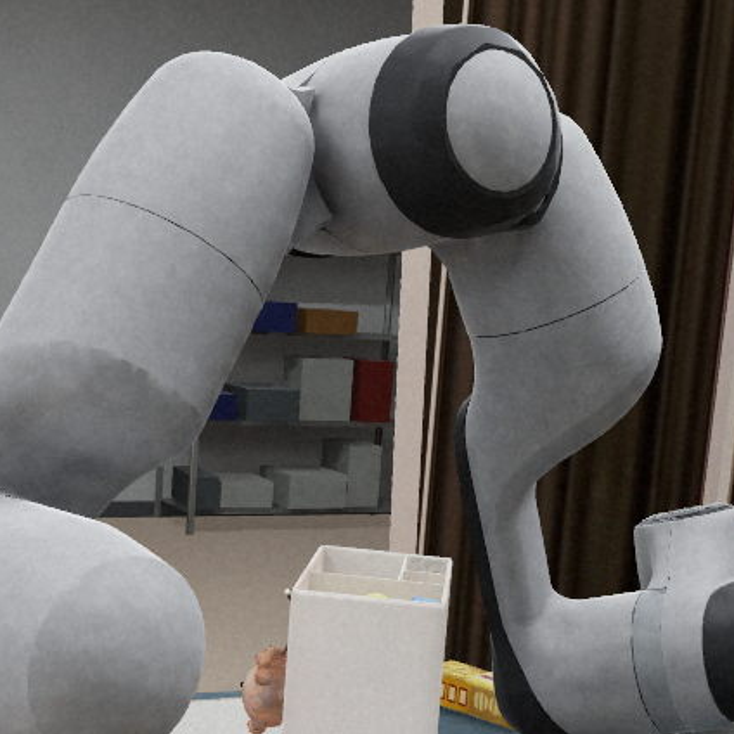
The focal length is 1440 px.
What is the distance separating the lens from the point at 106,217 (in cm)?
67.6

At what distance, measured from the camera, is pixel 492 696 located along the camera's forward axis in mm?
1638

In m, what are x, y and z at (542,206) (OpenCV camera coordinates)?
(0.092, -0.083, 0.778)

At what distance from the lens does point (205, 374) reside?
2.244 ft

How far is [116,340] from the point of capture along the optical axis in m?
0.655

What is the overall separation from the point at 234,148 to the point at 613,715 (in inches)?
18.00

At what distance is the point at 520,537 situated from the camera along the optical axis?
3.043ft

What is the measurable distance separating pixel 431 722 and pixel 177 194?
0.598 m

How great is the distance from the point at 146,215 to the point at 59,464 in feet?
0.418

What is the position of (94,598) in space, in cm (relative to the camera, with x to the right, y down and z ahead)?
(-11.0, 9.3, 57.1)

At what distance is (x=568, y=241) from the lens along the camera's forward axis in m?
0.818

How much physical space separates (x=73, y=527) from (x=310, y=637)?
0.556 metres

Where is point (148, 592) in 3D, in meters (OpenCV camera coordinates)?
(-0.090, 0.093, 0.585)

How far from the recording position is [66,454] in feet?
2.257

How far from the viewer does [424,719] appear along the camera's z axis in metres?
1.133

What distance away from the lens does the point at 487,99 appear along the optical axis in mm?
707

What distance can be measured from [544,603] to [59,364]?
1.416 feet
